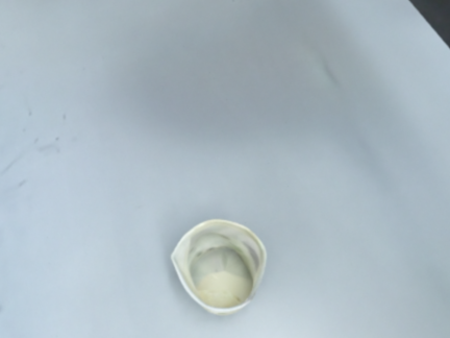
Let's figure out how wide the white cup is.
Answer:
It's about 6.8 centimetres across.
